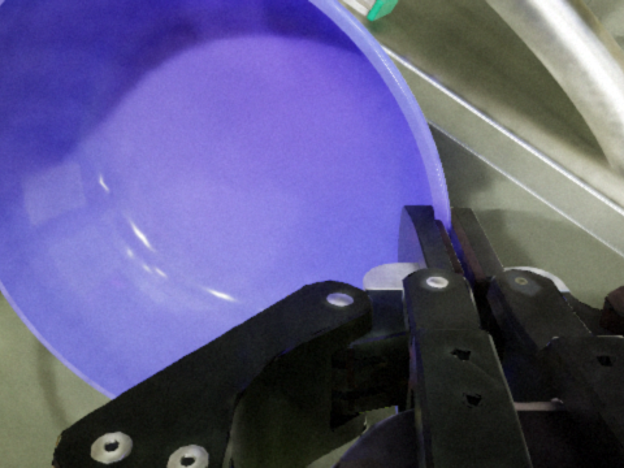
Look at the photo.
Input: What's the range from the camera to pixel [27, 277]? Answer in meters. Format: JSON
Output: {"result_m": 0.217}
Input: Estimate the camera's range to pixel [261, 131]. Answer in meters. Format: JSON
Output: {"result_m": 0.211}
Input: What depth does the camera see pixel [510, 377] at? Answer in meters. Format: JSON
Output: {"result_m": 0.118}
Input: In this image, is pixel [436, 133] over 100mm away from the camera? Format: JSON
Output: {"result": true}
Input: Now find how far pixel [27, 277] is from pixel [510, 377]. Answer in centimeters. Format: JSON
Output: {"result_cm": 15.7}
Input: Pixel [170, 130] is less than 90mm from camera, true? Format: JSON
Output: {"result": false}
